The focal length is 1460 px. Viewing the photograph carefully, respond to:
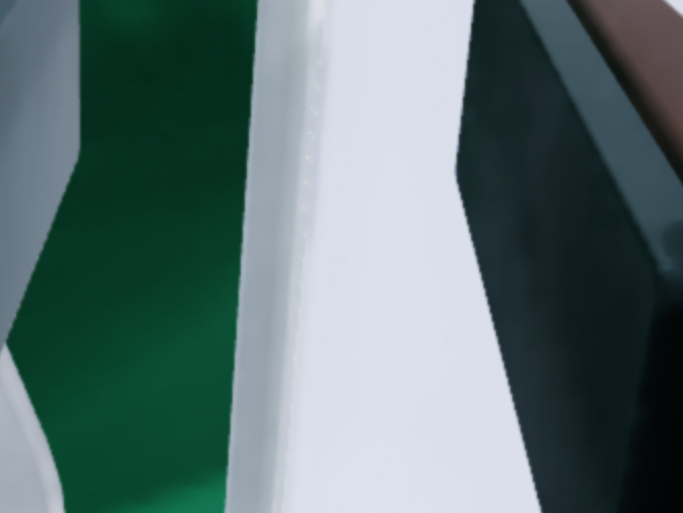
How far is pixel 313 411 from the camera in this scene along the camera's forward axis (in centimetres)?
17.6

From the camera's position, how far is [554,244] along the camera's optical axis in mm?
74

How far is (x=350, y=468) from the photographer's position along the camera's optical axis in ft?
0.608

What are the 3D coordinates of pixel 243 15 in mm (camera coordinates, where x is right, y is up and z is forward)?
(-30, 73, 445)

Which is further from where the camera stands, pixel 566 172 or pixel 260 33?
pixel 260 33

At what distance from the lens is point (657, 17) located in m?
0.084

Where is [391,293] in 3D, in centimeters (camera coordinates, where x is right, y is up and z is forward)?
(0.6, -0.4, 17.8)

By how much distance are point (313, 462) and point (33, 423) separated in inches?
1.66

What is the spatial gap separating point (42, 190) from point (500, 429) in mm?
119

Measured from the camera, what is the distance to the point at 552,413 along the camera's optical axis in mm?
72

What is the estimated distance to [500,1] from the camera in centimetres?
9.6

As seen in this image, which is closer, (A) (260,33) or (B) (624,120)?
(B) (624,120)

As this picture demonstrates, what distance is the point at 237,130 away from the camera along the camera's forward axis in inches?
18.12

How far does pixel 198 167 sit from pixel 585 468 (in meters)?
0.397

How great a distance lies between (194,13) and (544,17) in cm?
35.6

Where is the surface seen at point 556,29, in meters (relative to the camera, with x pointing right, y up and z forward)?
(0.012, 0.013, 0.084)

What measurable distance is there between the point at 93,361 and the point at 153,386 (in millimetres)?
27

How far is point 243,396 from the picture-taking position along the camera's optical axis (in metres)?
0.157

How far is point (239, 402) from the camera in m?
0.158

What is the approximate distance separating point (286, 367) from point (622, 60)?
7.9cm
